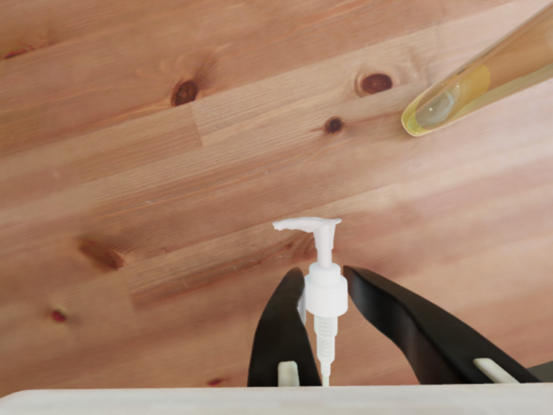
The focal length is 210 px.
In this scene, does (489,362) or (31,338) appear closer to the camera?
(489,362)

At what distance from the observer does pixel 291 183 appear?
0.221 m

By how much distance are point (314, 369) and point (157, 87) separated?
26.3 cm

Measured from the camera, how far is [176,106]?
217 millimetres

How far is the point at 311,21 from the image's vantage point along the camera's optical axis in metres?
0.214

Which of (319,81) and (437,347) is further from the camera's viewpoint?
(319,81)

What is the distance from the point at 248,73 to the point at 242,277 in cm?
20.9

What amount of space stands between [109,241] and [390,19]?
14.39 inches

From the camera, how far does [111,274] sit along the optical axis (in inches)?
8.83

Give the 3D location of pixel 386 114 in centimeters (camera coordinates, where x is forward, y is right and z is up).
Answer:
(21.9, 11.2, 9.5)

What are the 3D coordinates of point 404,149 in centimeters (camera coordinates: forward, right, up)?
(22.0, 13.2, 6.0)

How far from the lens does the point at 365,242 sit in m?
0.224

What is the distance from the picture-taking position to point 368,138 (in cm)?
22.0

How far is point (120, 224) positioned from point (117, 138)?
0.288 ft

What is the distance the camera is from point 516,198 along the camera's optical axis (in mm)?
223

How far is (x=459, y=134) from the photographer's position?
22.0cm

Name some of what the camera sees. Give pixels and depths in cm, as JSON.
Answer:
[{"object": "clear bottle", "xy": [531, 46], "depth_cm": 11.1}]

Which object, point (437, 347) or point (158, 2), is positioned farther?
point (158, 2)
